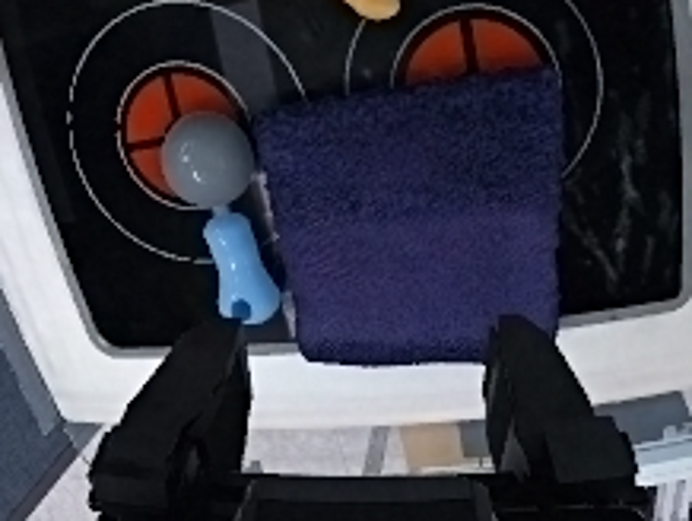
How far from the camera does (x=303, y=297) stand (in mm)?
234

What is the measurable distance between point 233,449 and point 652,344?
7.65 inches

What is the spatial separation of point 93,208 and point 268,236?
0.079m

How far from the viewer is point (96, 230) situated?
0.259 metres

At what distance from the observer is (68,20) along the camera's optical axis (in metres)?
0.218

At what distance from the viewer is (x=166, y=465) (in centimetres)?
9.8

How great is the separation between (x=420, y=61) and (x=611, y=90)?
2.66 inches

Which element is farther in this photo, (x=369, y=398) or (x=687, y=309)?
(x=369, y=398)

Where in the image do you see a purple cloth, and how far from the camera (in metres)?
(395,227), 0.220 metres

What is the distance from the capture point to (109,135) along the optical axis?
237 millimetres

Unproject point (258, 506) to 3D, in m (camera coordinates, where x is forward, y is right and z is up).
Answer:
(0.067, -0.010, -0.028)

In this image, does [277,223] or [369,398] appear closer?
[277,223]

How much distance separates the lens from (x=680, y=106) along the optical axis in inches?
7.64

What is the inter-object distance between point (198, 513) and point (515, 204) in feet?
0.493

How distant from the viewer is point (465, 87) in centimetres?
19.2

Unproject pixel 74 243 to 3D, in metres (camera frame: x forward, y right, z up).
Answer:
(0.264, -0.122, 0.005)

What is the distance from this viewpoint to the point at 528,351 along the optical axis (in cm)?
12.2
